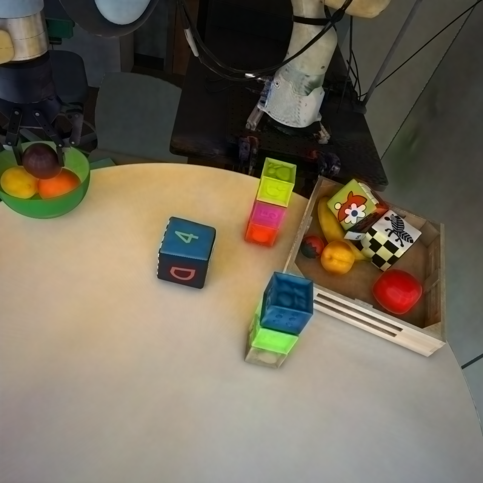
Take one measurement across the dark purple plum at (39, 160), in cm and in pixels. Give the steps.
True span ≈ 5.6 cm
Opposite edges: (33, 143), (47, 179)
Apparent span = √((47 - 33)² + (179 - 143)²) = 39 px
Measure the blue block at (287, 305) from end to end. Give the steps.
True span ≈ 7.4 cm
Opposite edges: (282, 330), (294, 276)
Apparent span = √((294 - 282)² + (330 - 276)²) = 55 px
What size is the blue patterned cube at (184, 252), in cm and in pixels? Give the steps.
True span ≈ 10.7 cm
Opposite edges: (177, 283), (193, 221)
Apparent span = √((193 - 177)² + (283 - 221)²) = 64 px
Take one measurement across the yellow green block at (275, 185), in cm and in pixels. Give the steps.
True span ≈ 7.5 cm
Opposite edges: (271, 203), (282, 161)
Apparent span = √((282 - 271)² + (203 - 161)²) = 43 px
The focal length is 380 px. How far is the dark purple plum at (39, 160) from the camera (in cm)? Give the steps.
Depth = focal length × true span / apparent span = 380 × 5.6 / 39 = 54.6 cm
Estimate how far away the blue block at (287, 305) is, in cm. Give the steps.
Depth = focal length × true span / apparent span = 380 × 7.4 / 55 = 51.1 cm
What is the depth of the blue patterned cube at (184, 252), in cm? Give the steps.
Depth = focal length × true span / apparent span = 380 × 10.7 / 64 = 63.5 cm
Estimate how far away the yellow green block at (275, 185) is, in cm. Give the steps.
Depth = focal length × true span / apparent span = 380 × 7.5 / 43 = 66.3 cm
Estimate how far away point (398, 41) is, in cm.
107.3
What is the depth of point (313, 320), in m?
0.65
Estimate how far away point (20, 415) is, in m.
0.47
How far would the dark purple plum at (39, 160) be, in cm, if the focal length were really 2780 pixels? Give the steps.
Depth = focal length × true span / apparent span = 2780 × 5.6 / 39 = 399.2 cm
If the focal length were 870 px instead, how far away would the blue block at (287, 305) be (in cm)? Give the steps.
Depth = focal length × true span / apparent span = 870 × 7.4 / 55 = 117.1 cm
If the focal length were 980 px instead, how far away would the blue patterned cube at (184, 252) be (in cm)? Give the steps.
Depth = focal length × true span / apparent span = 980 × 10.7 / 64 = 163.8 cm
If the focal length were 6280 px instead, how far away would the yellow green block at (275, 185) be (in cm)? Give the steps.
Depth = focal length × true span / apparent span = 6280 × 7.5 / 43 = 1095.3 cm
